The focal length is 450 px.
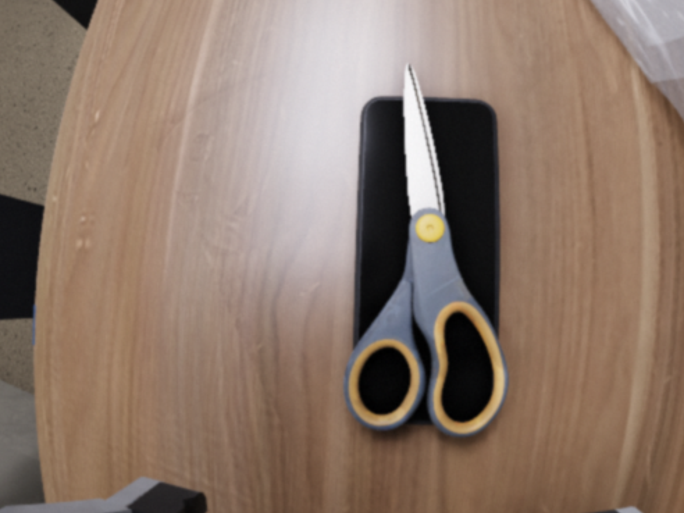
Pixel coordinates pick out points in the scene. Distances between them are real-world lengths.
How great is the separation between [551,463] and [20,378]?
157.2cm

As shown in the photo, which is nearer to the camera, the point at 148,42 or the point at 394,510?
the point at 394,510

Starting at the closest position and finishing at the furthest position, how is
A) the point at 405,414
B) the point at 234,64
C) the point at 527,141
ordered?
the point at 405,414 < the point at 527,141 < the point at 234,64

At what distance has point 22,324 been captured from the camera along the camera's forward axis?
47.78 inches

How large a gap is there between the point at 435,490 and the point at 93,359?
0.727ft

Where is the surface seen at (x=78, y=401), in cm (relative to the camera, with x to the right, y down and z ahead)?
(-17.6, 9.7, 25.6)

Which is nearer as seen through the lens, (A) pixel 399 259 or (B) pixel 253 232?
(A) pixel 399 259

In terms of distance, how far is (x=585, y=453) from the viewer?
217mm

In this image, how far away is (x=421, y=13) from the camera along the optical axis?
246 mm

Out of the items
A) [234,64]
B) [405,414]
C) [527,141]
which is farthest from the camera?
[234,64]

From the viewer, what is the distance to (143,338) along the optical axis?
25.3 centimetres

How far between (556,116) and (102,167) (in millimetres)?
285

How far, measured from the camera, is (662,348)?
0.216 meters

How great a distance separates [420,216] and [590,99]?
0.133 metres

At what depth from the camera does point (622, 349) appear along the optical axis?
21.9 centimetres

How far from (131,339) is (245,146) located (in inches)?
5.33

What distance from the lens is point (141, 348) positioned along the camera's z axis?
0.252 metres

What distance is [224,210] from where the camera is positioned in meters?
0.252

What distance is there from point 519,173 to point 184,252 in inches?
7.71

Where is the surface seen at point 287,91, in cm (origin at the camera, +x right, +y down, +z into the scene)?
(-3.4, -9.7, 25.2)

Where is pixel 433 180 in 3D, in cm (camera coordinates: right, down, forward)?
(4.6, -3.9, 22.3)

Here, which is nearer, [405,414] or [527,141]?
[405,414]

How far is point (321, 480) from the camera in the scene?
9.24 inches
